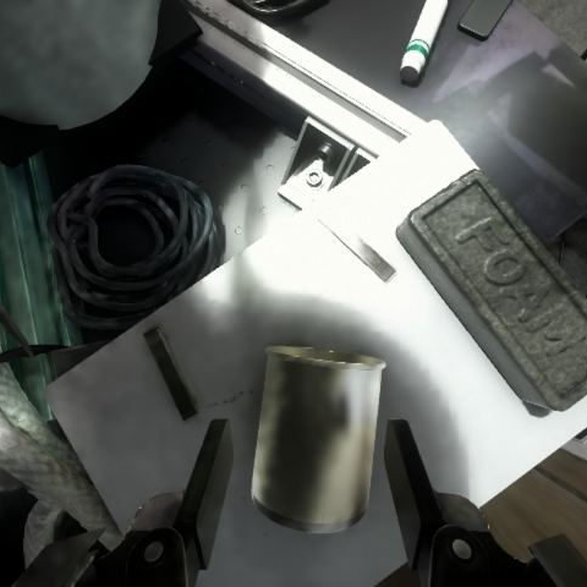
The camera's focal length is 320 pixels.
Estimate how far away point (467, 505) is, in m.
0.089
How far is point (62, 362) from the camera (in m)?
0.217
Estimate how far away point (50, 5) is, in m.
0.174
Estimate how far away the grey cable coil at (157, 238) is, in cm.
23.9
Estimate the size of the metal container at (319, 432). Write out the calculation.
Real size ~ 8.8 cm
Opposite edges: (304, 531), (326, 349)
Apparent size = sqrt((326 - 304)**2 + (531 - 349)**2) = 183 px
